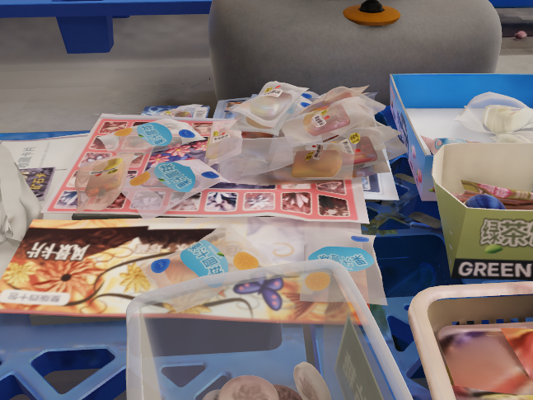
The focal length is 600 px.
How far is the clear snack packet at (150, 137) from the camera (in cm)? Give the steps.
Physical size ~ 11.4 cm
Opposite edges: (107, 150), (190, 126)
Apparent size = sqrt((190 - 107)**2 + (150 - 126)**2) = 86 px
Depth = focal length * physical size / apparent size = 600 * 11.4 / 86 = 79.5 cm
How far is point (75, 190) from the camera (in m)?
0.661
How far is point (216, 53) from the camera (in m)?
1.083
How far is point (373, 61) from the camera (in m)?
0.974
